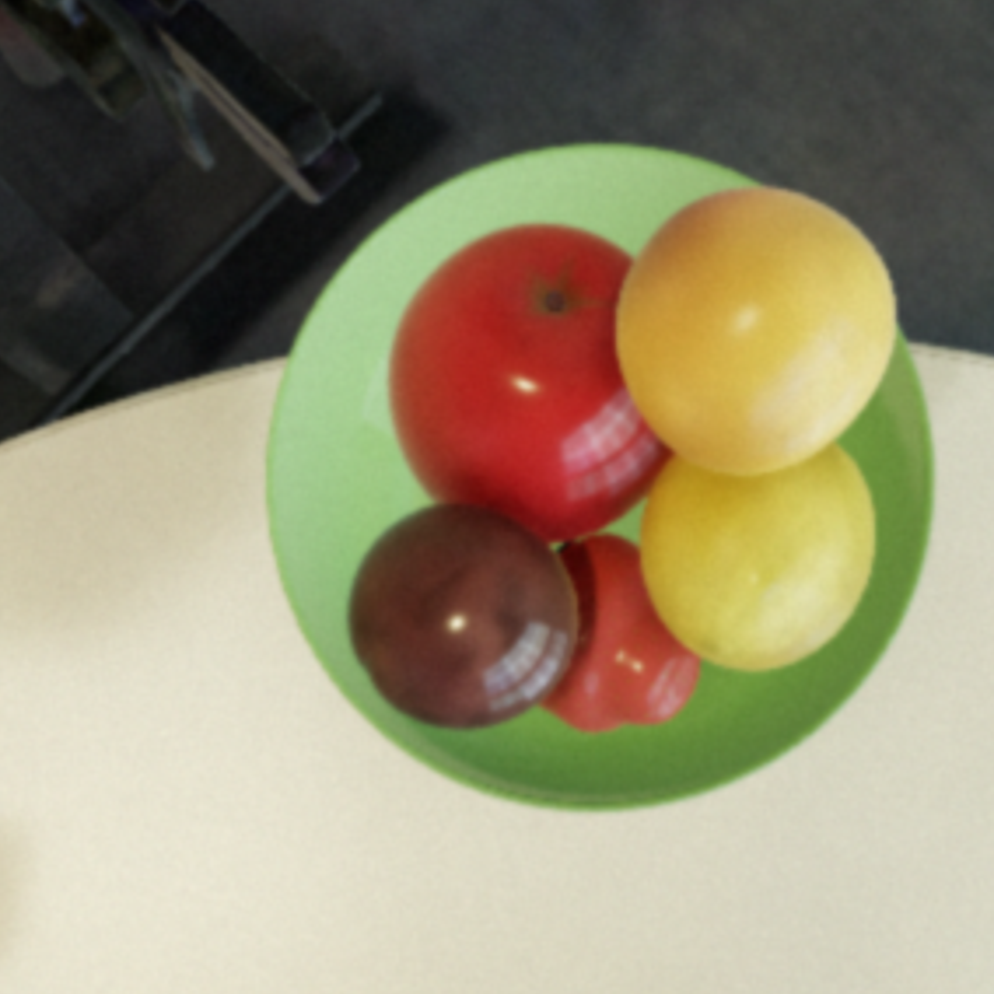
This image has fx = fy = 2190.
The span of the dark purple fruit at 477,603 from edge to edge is 5 cm.
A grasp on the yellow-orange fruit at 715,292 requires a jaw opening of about 6 cm.
